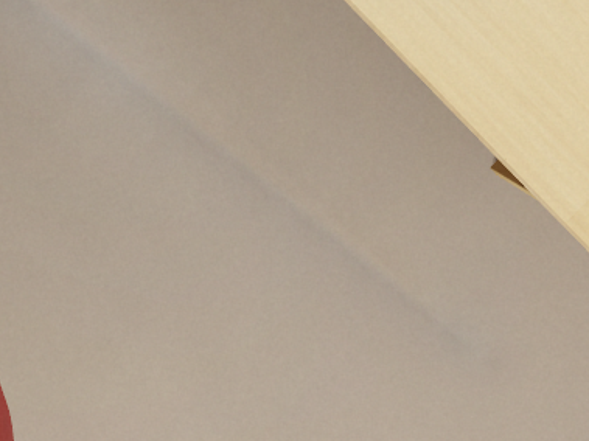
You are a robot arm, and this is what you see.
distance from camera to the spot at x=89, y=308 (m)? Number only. 1.24
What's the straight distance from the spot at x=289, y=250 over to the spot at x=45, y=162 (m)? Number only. 0.34
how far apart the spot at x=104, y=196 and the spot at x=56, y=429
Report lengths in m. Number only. 0.34
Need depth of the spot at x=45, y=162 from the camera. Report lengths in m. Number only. 1.18
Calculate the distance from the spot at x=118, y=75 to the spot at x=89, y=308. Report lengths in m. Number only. 0.31
